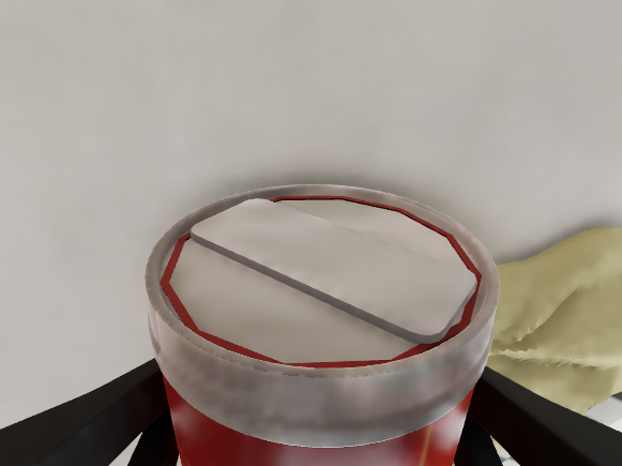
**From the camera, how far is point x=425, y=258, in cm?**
~7.9 centimeters

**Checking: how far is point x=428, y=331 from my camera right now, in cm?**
~6.2 centimeters

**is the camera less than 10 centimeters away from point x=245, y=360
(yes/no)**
Yes

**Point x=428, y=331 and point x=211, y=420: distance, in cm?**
~3.5 centimeters

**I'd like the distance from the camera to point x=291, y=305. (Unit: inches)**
~2.7 inches

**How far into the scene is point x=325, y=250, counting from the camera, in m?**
~0.081 meters

